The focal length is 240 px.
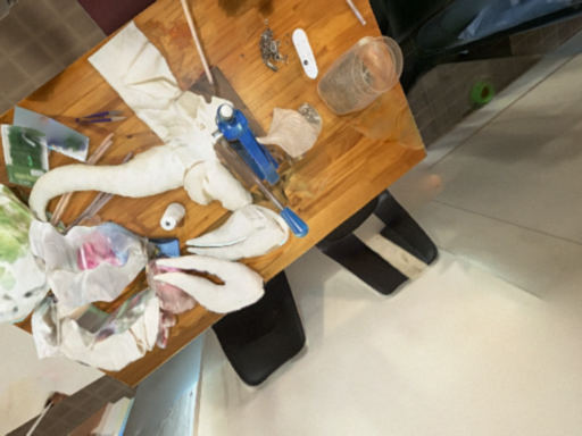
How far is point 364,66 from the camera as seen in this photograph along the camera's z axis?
2.111 ft

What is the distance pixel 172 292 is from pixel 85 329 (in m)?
0.224

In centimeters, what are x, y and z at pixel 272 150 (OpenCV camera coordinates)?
(-5.5, -19.7, 68.7)

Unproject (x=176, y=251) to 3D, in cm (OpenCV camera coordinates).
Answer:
(-34.4, 10.1, 71.1)

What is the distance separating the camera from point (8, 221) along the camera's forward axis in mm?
486

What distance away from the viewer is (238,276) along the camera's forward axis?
73.9 cm

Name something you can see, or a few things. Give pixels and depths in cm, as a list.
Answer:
- blue eyelet press (241,122): 41.5 cm
- green packet (22,170): 56.1 cm
- crumpled white bag (96,340): 62.9 cm

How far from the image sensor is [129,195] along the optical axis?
0.624 m

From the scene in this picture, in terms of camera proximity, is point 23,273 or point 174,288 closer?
point 23,273

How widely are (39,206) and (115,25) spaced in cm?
75.0

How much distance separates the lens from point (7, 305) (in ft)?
1.714

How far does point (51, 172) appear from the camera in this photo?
560 millimetres

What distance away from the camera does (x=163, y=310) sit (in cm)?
73.8

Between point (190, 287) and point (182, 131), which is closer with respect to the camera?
point (182, 131)

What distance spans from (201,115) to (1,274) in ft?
1.767

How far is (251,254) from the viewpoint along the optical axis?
2.463 feet

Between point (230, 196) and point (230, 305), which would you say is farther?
point (230, 305)

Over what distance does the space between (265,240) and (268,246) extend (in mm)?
31
